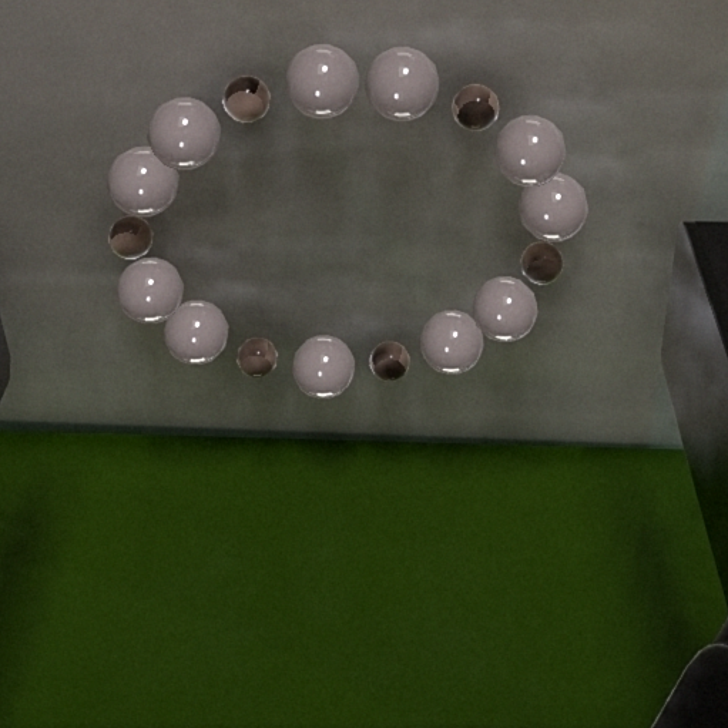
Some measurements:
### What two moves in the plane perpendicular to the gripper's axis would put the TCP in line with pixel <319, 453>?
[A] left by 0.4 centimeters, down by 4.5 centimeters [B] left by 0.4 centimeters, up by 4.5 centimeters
[A] left by 0.4 centimeters, down by 4.5 centimeters

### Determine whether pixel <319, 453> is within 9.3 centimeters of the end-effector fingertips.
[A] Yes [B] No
[A] Yes

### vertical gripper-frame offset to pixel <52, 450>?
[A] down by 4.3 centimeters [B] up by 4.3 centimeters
[A] down by 4.3 centimeters

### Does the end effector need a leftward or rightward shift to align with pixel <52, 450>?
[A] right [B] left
[B] left

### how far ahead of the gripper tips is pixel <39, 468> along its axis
0.7 centimeters.

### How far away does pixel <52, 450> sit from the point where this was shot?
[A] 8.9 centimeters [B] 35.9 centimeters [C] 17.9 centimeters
[C] 17.9 centimeters

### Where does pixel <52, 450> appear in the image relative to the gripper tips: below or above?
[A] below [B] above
[A] below

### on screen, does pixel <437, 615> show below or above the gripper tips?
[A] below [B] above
[A] below

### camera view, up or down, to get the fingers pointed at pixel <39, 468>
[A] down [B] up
[A] down

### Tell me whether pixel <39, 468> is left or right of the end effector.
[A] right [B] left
[B] left

